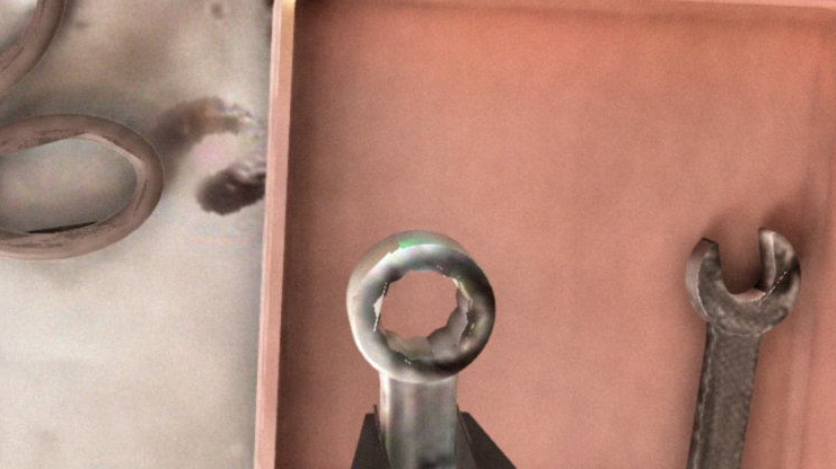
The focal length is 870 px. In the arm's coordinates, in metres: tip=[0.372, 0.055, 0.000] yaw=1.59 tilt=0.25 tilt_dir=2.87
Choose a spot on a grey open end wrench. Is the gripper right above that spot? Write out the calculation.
Grey open end wrench: pixel (738, 315)
Going straight down, the gripper lands at: (358, 308)
Error right in the image ≈ 0.075 m
Error up in the image ≈ -0.001 m
Image right, in the arm's axes = (cos(yaw), sin(yaw)) = (cos(1.59), sin(1.59)) = (-0.019, 1.000)
Image up, in the arm's axes = (-sin(yaw), cos(yaw)) = (-1.000, -0.019)
Move = error right · image right + error up · image up = 0.075 · (-0.019, 1.000) + (-0.001) · (-1.000, -0.019) = (0.000, 0.075) m
New position = tip + move = (0.372, 0.055) + (0.000, 0.075) = (0.372, 0.130) m
Length of the move = √(0.000² + 0.075²) = 0.075 m
Lined up (within 0.02 m)? 0.075 ≥ 0.02, so no
